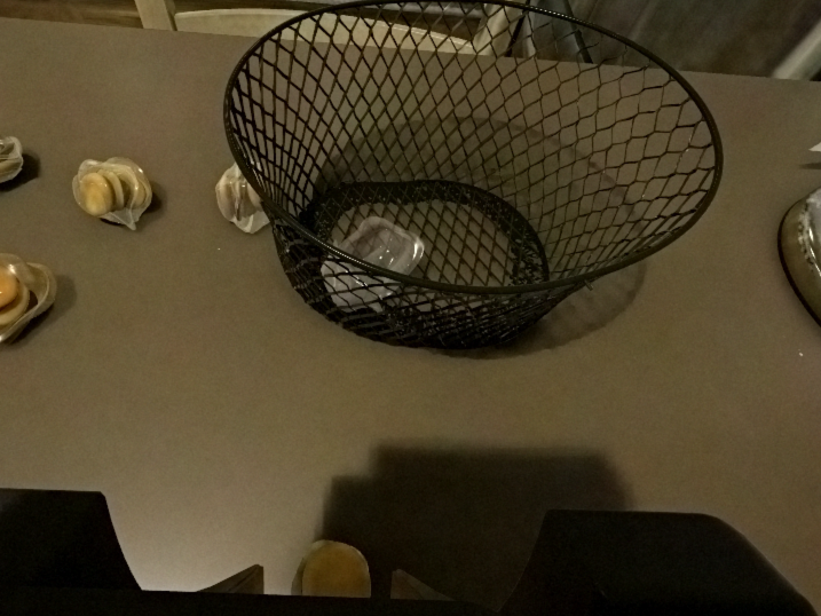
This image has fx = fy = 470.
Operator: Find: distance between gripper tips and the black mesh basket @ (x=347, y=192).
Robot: Approximately 21.0 centimeters
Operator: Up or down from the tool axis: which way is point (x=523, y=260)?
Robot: Up
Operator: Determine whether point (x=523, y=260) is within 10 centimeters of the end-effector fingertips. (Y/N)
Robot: N
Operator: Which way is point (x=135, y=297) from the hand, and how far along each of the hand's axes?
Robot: 10.7 centimeters left, then 4.3 centimeters up, then 12.5 centimeters forward
